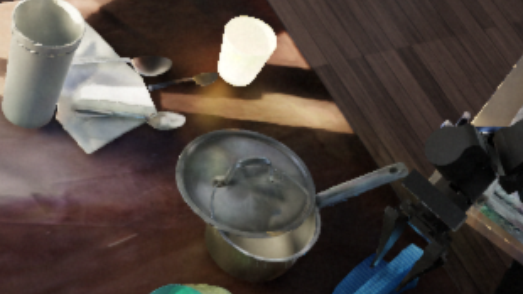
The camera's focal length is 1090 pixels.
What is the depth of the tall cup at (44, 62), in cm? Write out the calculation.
Physical span ≈ 7.7 cm
Edge pixels: (8, 58), (70, 66)
Span in the image = sqrt((70 - 8)^2 + (66 - 58)^2) = 63 px
Distance = focal length * physical span / span in the image = 1090 * 7.7 / 63 = 133.2 cm
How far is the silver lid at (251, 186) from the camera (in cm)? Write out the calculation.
Physical span ≈ 19.4 cm
Edge pixels: (178, 157), (312, 210)
Span in the image = sqrt((312 - 178)^2 + (210 - 157)^2) = 144 px
Distance = focal length * physical span / span in the image = 1090 * 19.4 / 144 = 146.8 cm
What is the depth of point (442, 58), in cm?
310.3
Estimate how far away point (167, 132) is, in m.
1.590
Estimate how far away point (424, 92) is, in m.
2.985
